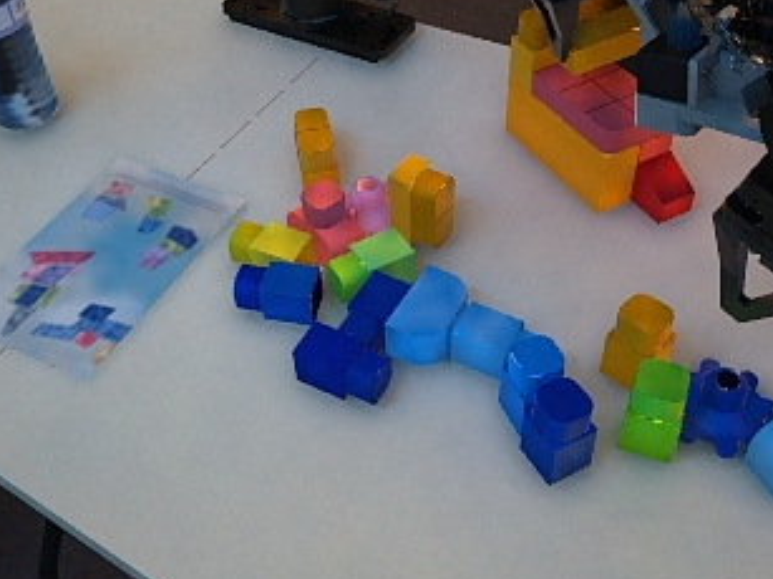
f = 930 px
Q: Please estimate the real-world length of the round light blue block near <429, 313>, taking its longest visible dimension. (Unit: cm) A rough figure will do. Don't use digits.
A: seven centimetres
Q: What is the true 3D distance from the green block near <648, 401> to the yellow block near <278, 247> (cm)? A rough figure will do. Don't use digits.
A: twenty-seven centimetres
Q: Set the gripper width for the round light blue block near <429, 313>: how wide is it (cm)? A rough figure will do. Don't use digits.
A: four centimetres
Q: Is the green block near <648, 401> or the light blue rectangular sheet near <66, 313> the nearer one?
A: the green block
